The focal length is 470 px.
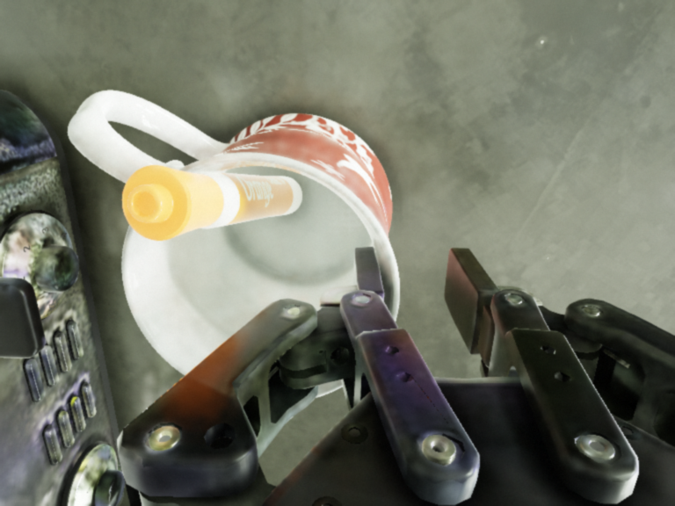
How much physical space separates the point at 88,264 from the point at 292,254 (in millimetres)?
118

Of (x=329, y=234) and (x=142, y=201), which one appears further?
(x=329, y=234)

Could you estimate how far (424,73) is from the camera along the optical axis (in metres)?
0.21

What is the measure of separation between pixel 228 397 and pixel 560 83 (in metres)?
0.20

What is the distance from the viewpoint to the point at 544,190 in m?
0.23

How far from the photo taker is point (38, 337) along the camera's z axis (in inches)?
6.82

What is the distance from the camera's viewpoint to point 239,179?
0.15m

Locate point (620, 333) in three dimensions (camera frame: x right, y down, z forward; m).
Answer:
(0.068, 0.019, 0.113)

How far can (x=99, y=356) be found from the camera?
27.5 centimetres

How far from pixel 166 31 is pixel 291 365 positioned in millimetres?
169

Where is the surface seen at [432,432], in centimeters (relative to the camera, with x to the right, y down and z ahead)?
(1.6, 3.0, 7.7)

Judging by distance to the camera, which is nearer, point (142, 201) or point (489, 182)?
point (142, 201)

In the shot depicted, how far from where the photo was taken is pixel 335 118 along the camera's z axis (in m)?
0.22

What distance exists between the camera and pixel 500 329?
0.380 feet

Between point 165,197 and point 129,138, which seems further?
point 129,138

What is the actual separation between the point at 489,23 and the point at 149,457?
0.20m

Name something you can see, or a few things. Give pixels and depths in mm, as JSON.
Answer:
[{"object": "orange pen", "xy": [284, 193], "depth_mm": 194}]

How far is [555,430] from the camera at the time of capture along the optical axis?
3.07 inches
